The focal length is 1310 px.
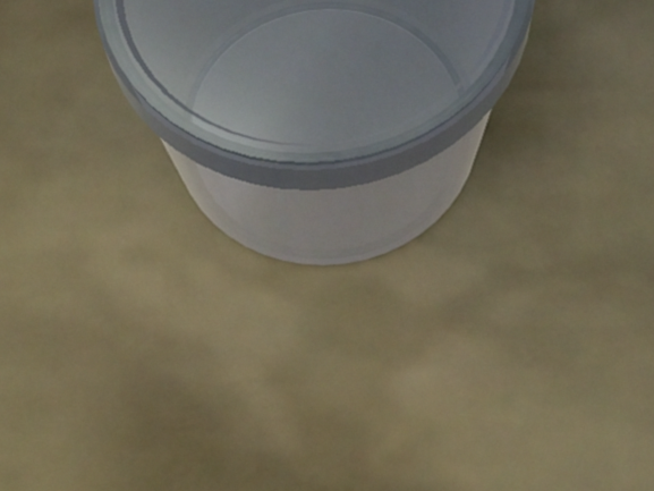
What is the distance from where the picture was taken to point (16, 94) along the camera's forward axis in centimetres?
23.7

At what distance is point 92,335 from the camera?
21.8cm

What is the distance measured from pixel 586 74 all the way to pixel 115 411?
10.1cm

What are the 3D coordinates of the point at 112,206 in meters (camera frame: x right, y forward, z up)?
(-0.037, 0.227, 0.007)

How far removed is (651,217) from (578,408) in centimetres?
3.6

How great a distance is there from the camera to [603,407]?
209 millimetres

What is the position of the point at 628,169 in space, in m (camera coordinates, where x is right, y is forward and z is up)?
(0.051, 0.226, 0.013)

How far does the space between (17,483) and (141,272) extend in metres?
0.041

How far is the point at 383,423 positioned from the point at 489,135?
5.5cm

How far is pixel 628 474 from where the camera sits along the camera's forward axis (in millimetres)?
205

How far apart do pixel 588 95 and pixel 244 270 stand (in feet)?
0.222

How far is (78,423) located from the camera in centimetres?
21.2

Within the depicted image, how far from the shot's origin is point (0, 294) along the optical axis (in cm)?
22.1

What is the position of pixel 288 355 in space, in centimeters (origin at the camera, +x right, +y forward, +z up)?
(-0.6, 21.5, -1.8)

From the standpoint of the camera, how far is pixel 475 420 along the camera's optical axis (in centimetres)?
20.9

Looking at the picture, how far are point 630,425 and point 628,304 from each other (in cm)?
2.1

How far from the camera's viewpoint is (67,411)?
212 millimetres

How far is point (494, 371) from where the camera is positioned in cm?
21.2
